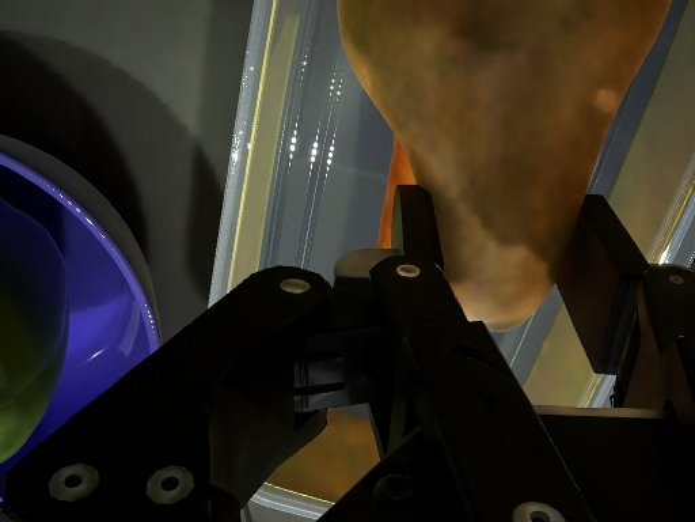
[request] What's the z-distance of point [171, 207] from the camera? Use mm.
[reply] 271 millimetres
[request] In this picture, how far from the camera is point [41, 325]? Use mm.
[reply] 219 millimetres
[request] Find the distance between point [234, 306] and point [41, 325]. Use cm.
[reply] 12.7 centimetres
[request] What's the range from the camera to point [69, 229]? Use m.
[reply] 0.277 metres
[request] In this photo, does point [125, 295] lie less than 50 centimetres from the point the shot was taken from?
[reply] yes
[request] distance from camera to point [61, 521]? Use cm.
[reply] 7.7 centimetres
